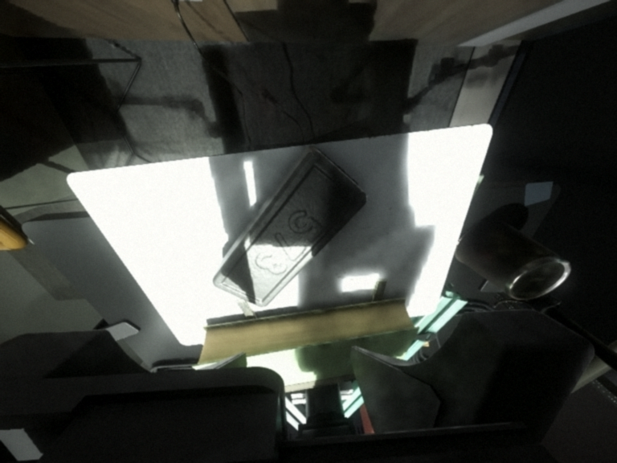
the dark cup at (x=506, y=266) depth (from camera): 19.9 cm.
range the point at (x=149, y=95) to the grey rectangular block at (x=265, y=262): 122.8 cm.
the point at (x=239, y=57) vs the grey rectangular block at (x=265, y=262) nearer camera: The grey rectangular block at (x=265, y=262).
